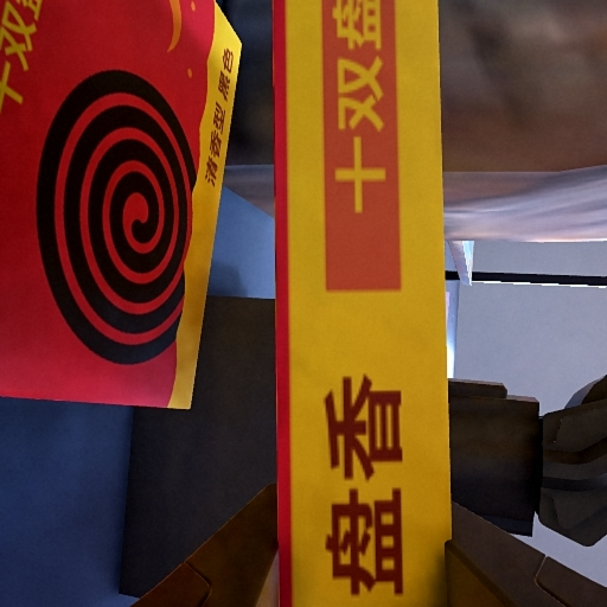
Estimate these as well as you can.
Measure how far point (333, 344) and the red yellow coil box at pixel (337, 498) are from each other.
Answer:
From point (333, 344) to the red yellow coil box at pixel (337, 498) it is 2.0 cm.
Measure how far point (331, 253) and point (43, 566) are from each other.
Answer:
From point (331, 253) to point (43, 566) it is 21.2 cm.
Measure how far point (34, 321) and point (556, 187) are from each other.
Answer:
From point (34, 321) to point (556, 187) it is 27.2 cm.
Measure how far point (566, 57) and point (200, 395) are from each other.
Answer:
From point (566, 57) to point (200, 395) it is 24.3 cm.
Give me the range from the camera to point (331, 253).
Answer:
The camera is separated from point (331, 253) by 8.1 cm.
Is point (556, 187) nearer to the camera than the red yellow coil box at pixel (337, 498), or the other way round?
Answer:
Of the red yellow coil box at pixel (337, 498) and point (556, 187), the one in front from the camera's view is the red yellow coil box at pixel (337, 498).
